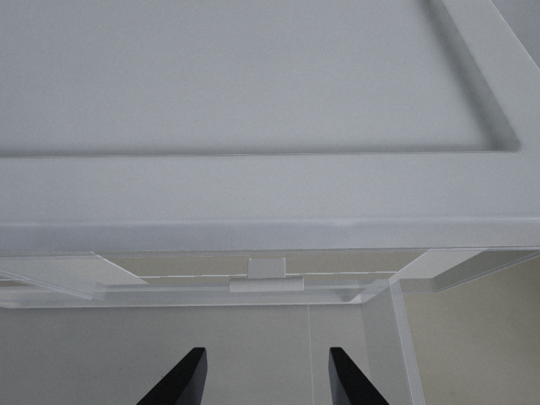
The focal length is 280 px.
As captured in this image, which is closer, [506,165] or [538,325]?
[506,165]

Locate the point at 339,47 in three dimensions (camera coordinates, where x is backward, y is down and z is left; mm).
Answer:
(-95, -53, -24)

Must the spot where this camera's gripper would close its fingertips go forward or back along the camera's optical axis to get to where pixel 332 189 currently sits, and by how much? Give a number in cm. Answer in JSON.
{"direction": "back", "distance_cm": 3.5}

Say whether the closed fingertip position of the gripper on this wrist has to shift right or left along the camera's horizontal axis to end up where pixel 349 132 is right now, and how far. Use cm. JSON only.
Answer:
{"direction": "right", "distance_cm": 2.3}

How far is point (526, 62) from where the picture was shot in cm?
8.4

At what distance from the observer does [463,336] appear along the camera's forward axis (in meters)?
0.26

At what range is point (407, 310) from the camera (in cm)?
26.9

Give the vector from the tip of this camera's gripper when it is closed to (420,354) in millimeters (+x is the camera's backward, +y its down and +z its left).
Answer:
(-150, 82, -139)

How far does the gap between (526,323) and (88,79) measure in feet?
1.25

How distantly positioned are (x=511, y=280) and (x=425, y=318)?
104 millimetres

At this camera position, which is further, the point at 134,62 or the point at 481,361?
the point at 481,361

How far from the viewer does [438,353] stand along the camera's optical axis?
25.0cm

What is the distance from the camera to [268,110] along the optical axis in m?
0.08

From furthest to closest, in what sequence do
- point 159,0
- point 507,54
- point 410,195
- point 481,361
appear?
1. point 481,361
2. point 159,0
3. point 507,54
4. point 410,195

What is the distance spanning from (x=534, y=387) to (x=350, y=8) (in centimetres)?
33.3

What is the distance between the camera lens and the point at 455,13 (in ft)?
0.32

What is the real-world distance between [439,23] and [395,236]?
8.6 cm

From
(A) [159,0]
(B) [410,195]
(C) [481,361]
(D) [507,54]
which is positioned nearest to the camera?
(B) [410,195]

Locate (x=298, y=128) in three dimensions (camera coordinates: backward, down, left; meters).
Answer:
(-0.078, -0.021, -0.008)

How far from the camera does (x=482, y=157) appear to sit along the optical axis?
0.221 feet

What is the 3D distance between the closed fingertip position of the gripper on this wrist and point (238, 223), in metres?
0.06

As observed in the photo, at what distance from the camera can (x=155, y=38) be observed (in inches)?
3.98

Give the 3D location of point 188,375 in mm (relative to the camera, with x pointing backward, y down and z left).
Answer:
(-84, 51, 24)

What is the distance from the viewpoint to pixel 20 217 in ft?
0.21

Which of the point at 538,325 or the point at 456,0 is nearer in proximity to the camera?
the point at 456,0
